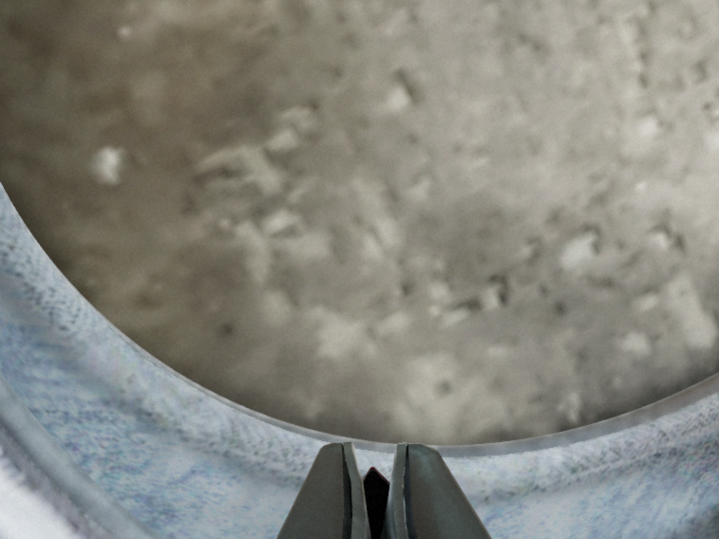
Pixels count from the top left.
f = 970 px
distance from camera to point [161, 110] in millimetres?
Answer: 309 millimetres
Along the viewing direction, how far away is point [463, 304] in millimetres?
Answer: 344 millimetres
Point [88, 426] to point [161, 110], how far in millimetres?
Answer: 102 millimetres
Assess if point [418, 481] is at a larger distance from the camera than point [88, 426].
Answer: No
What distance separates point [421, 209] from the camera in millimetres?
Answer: 332 millimetres
